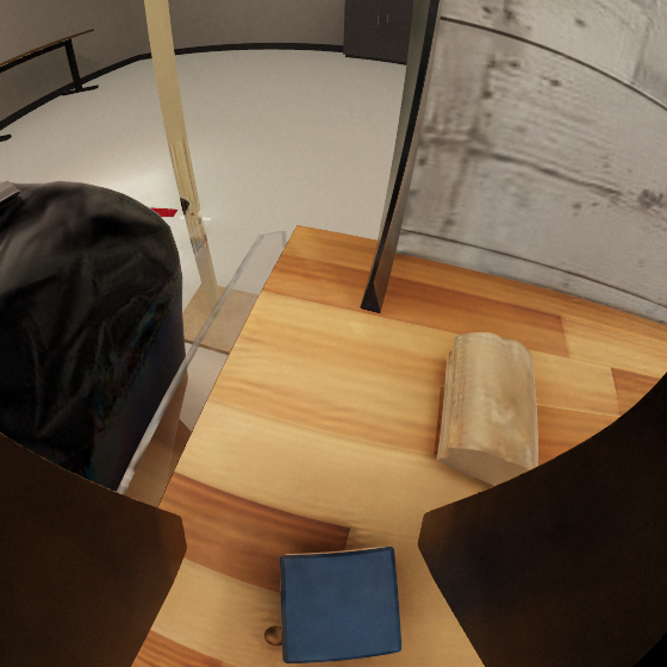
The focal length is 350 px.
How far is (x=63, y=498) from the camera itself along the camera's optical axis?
1.20 inches

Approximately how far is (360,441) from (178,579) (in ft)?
0.27

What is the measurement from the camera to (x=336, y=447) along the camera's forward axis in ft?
0.40

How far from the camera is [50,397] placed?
0.575 feet

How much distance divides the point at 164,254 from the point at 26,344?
0.20 m

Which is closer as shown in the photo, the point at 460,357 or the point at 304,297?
the point at 460,357

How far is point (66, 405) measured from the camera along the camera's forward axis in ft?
0.62

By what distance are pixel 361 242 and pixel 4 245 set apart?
0.880ft

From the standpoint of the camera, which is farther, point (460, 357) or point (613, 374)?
point (613, 374)

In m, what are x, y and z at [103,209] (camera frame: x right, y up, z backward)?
(-0.169, 0.089, -0.203)

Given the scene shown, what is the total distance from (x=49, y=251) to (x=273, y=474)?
184 millimetres

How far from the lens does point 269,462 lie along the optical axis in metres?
0.12

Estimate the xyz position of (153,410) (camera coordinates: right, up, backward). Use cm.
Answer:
(-19.0, -8.7, -33.1)

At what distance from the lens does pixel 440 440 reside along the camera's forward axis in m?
0.12

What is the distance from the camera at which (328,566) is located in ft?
0.24

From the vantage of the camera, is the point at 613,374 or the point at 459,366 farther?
the point at 613,374

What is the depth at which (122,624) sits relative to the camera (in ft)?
0.12
